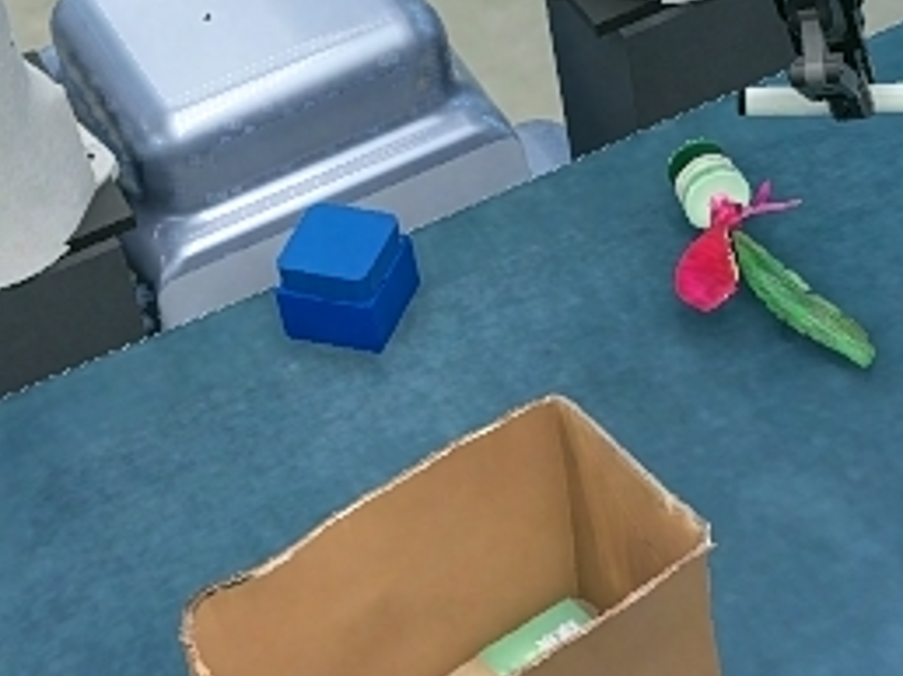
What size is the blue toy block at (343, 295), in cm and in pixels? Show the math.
Actual span ~ 8.5 cm
Edge pixels: (335, 346), (359, 207)
Span in pixels = sqrt((359 - 335)**2 + (346 - 207)**2) = 141 px
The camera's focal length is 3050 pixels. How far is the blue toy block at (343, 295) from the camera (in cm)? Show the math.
Depth = focal length * actual span / span in pixels = 3050 * 8.5 / 141 = 183.9 cm
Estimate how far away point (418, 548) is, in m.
1.553
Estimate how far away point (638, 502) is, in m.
1.516
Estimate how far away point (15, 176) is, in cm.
189.5
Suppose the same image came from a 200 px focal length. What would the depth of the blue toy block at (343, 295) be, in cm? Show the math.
Depth = focal length * actual span / span in pixels = 200 * 8.5 / 141 = 12.1 cm
